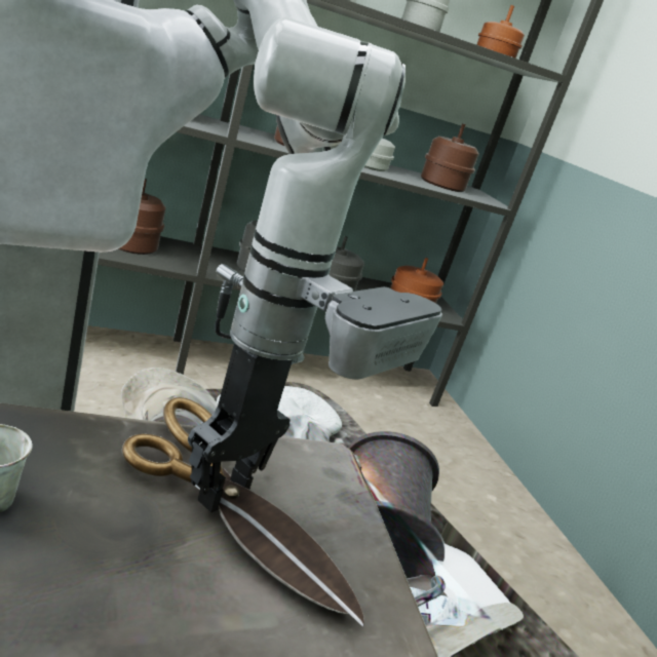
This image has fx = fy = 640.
Could you estimate how far the white sheet @ (459, 572) is from the camera (feet)?
4.5
Could you estimate how far the large scissors @ (290, 550) is from the camera (feet)?
1.6
Could you estimate how far the surface at (338, 543) is from the camera (feet)?
1.8
Could you estimate how far the surface at (440, 556) is from the camera (feet)?
4.6
Could you estimate how far the surface at (610, 224) is from the camera (feet)?
7.1
Could you estimate how far the surface at (417, 569) is from the camera (feet)?
4.7
What depth would a depth sensor at the camera report for the surface at (645, 465) (feet)?
6.1
